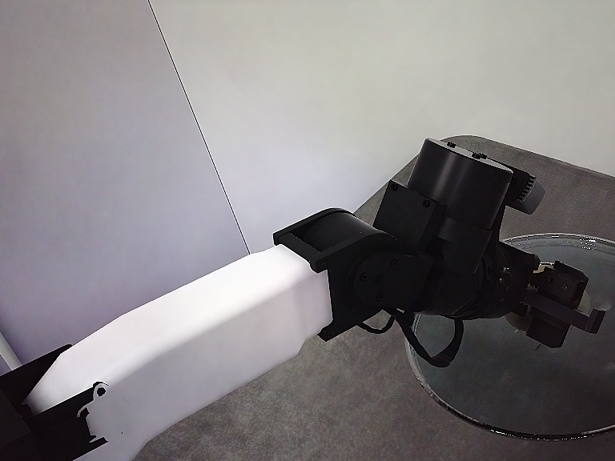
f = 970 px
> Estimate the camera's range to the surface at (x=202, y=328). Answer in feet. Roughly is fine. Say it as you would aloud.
two feet
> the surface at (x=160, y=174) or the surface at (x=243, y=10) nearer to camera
the surface at (x=243, y=10)
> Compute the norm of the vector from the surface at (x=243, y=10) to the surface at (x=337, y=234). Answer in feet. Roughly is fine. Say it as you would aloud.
three feet
